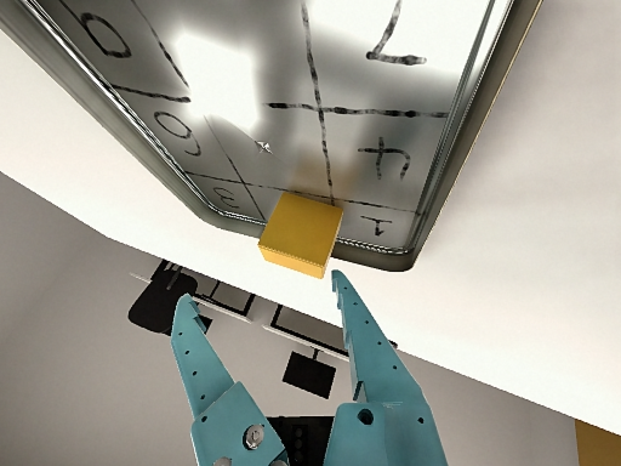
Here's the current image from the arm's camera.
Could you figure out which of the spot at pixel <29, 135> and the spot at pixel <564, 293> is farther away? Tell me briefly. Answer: The spot at pixel <29, 135>, by depth.
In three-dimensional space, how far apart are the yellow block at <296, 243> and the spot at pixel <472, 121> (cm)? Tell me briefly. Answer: Somewhere around 9.4 cm.
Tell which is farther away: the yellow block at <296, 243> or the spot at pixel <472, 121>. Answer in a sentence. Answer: The yellow block at <296, 243> is deeper.
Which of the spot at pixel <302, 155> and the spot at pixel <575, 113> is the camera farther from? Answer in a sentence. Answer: The spot at pixel <302, 155> is the farther one.
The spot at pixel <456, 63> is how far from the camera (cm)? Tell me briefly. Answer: Close to 6.8 cm.
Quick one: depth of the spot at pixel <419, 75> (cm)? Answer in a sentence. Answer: I'd estimate 7.4 cm.
